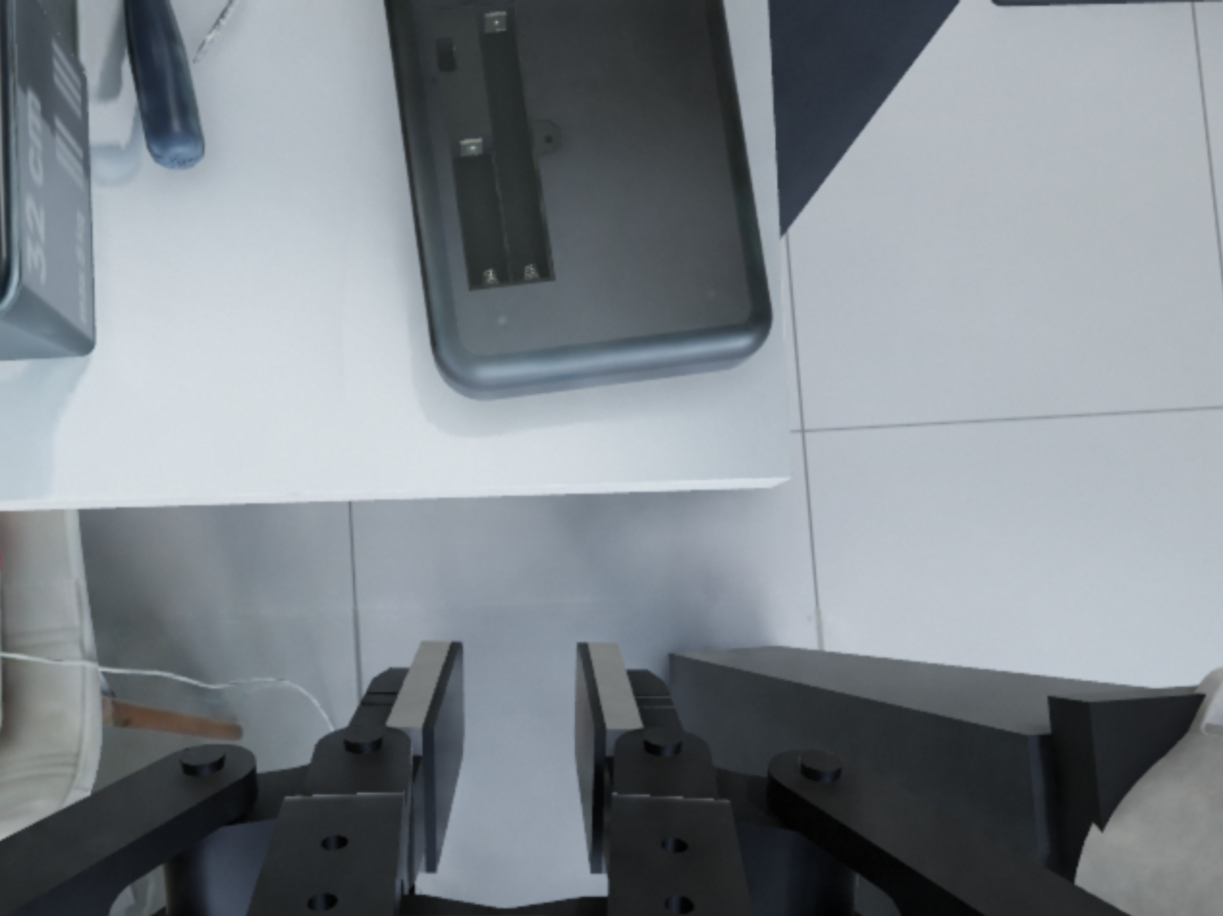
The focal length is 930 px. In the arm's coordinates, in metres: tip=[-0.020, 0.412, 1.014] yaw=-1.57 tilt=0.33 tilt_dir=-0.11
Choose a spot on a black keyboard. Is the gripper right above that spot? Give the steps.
Black keyboard: at (614, 118)
Spot straight below the gripper: (500, 626)
Gap right in the image ≈ 0.036 m
Gap up in the image ≈ 0.201 m
Image right, in the arm's axes = (cos(yaw), sin(yaw)) = (cos(-1.57), sin(-1.57)) = (0.001, -1.000)
Image up, in the arm's axes = (-sin(yaw), cos(yaw)) = (1.000, 0.001)
Move = gap right · image right + gap up · image up = 0.036 · (0.001, -1.000) + 0.201 · (1.000, 0.001) = (0.201, -0.036) m
Goal = tip + move = (-0.020, 0.412) + (0.201, -0.036) = (0.181, 0.376) m
Length of the move = √(0.201² + (-0.036)²) = 0.204 m
Lined up (within 0.02 m)? 0.204 ≥ 0.02, so no
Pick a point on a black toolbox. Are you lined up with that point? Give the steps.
Black toolbox: at (47, 243)
Spot straight below the gripper: (500, 626)
Gap right in the image ≈ -0.161 m
Gap up in the image ≈ 0.141 m
Image right, in the arm's axes = (cos(yaw), sin(yaw)) = (cos(-1.57), sin(-1.57)) = (0.001, -1.000)
Image up, in the arm's axes = (-sin(yaw), cos(yaw)) = (1.000, 0.001)
Move = gap right · image right + gap up · image up = -0.161 · (0.001, -1.000) + 0.141 · (1.000, 0.001) = (0.141, 0.161) m
Goal = tip + move = (-0.020, 0.412) + (0.141, 0.161) = (0.121, 0.573) m
Length of the move = √(0.141² + 0.161²) = 0.214 m
Lined up (within 0.02 m)? 0.214 ≥ 0.02, so no
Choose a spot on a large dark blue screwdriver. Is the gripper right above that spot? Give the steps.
Large dark blue screwdriver: at (161, 54)
Spot straight below the gripper: (500, 626)
Gap right in the image ≈ -0.136 m
Gap up in the image ≈ 0.226 m
Image right, in the arm's axes = (cos(yaw), sin(yaw)) = (cos(-1.57), sin(-1.57)) = (0.001, -1.000)
Image up, in the arm's axes = (-sin(yaw), cos(yaw)) = (1.000, 0.001)
Move = gap right · image right + gap up · image up = -0.136 · (0.001, -1.000) + 0.226 · (1.000, 0.001) = (0.226, 0.136) m
Goal = tip + move = (-0.020, 0.412) + (0.226, 0.136) = (0.206, 0.548) m
Length of the move = √(0.226² + 0.136²) = 0.264 m
Lined up (within 0.02 m)? 0.264 ≥ 0.02, so no
